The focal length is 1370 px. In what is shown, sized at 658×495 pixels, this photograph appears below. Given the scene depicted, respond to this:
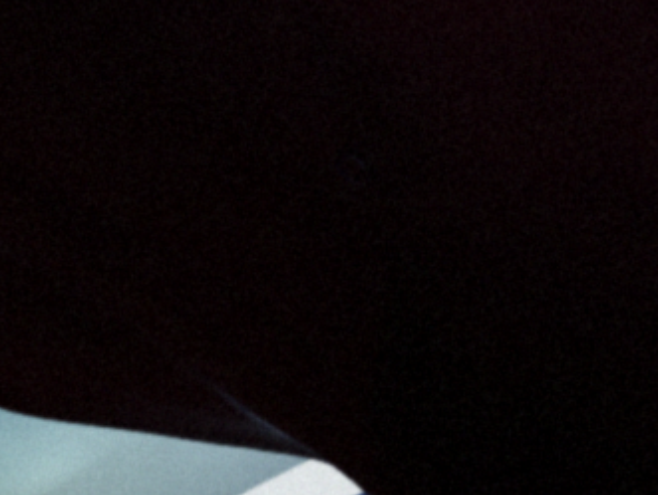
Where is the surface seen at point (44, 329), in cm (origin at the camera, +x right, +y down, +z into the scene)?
(-4.6, 1.3, 21.9)

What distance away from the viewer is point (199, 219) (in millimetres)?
208

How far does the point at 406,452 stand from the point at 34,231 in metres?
0.065

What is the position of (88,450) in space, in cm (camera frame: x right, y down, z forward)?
(-6.8, 5.7, 38.4)

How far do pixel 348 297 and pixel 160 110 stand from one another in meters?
0.039

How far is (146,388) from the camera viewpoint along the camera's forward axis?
223 mm

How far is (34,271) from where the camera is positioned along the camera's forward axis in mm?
214

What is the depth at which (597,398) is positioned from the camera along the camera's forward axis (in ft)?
0.568

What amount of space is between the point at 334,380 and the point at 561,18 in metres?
0.073

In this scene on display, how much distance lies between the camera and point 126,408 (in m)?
0.231

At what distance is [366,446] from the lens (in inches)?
7.80

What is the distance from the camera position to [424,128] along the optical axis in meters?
0.178

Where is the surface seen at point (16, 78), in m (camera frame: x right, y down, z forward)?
(-0.045, -0.024, 0.196)

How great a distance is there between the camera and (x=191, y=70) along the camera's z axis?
0.193 m

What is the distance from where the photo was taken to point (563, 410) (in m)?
0.177

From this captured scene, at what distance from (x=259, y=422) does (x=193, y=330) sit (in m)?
0.020
